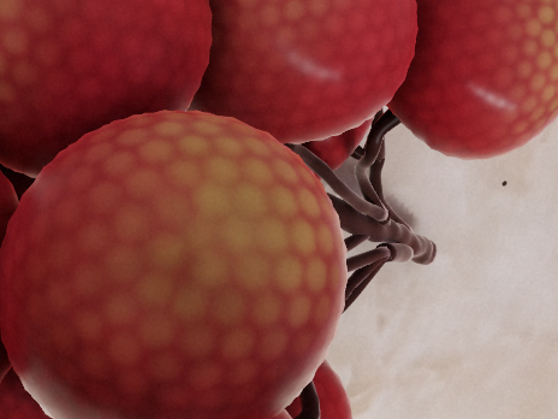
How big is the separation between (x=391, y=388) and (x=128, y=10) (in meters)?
0.175

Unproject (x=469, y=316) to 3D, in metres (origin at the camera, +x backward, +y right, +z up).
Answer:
(-0.252, 0.058, -0.033)

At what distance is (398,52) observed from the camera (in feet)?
0.363

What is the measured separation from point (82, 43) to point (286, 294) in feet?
0.118

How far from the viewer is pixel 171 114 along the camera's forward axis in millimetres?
76

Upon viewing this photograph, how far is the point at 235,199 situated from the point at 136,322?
0.045ft

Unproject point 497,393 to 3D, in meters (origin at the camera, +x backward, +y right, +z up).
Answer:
(-0.270, 0.071, -0.061)

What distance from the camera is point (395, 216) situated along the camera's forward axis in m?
0.192

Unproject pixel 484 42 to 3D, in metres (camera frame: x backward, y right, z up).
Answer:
(-0.122, 0.030, 0.025)

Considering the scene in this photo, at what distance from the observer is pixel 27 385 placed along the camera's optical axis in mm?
78

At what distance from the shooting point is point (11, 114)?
8.5 centimetres

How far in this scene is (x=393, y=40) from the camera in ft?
0.358

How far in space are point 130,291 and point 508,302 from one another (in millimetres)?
216

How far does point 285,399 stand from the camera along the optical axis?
0.079 metres

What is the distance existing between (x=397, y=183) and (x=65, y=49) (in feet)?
0.487

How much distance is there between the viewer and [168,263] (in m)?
0.065

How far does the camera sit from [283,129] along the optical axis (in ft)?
0.363
